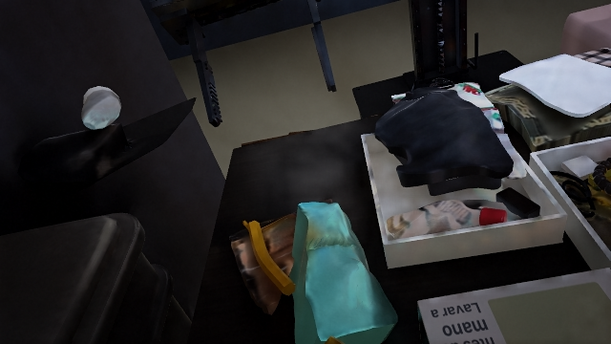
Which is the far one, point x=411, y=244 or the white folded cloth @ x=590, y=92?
white folded cloth @ x=590, y=92

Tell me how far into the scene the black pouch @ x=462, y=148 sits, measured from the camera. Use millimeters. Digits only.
352

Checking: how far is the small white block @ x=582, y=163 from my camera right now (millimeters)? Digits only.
345

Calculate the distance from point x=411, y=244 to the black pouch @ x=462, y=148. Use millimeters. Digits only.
104

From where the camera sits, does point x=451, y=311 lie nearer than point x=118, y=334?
Yep.

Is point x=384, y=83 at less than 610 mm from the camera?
Nope.

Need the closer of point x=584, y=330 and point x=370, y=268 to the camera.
point x=584, y=330

